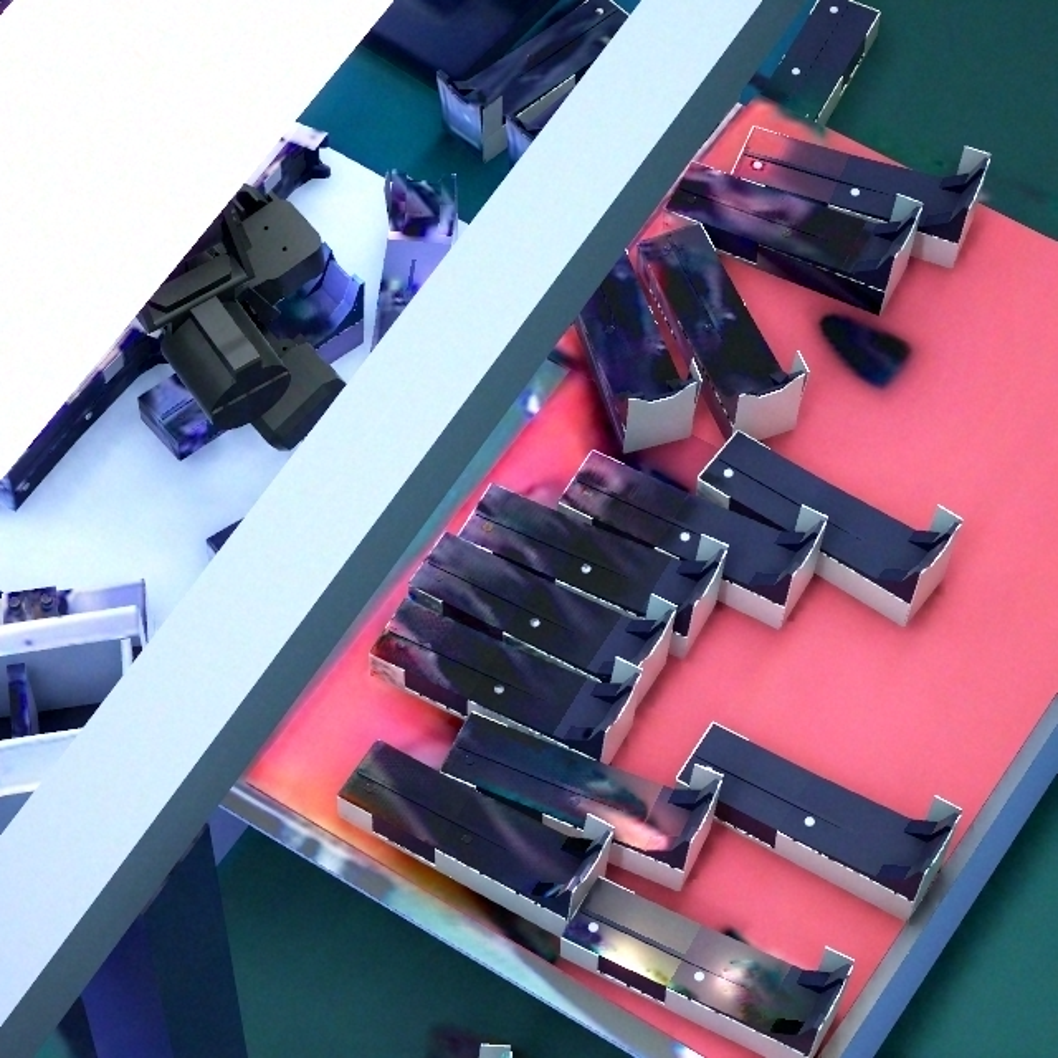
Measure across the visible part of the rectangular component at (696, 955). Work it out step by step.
Real span ≈ 16.4 cm
Edges: (581, 901), (832, 1019)
Span in pixels = √((832 - 581)² + (1019 - 901)²) = 277 px
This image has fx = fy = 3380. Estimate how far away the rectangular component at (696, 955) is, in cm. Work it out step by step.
Depth = focal length × real span / span in pixels = 3380 × 16.4 / 277 = 200.1 cm
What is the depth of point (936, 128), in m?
2.403
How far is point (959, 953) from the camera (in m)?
2.059
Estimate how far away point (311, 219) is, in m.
2.352
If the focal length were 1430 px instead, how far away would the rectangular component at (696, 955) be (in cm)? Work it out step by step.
Depth = focal length × real span / span in pixels = 1430 × 16.4 / 277 = 84.7 cm
